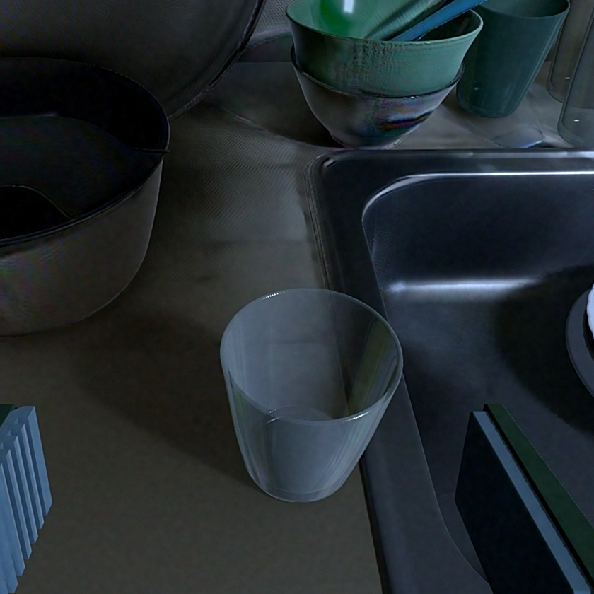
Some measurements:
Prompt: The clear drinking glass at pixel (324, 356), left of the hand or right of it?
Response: right

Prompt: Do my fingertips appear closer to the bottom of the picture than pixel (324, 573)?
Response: no

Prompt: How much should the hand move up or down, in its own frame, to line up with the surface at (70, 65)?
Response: up 51mm

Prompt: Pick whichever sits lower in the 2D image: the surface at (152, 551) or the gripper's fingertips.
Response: the surface at (152, 551)

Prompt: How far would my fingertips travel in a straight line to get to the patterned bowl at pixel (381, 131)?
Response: 449mm

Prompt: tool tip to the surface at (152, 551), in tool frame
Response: left 49mm; down 153mm; forward 128mm

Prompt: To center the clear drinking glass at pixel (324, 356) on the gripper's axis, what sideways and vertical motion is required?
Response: right 38mm; down 79mm

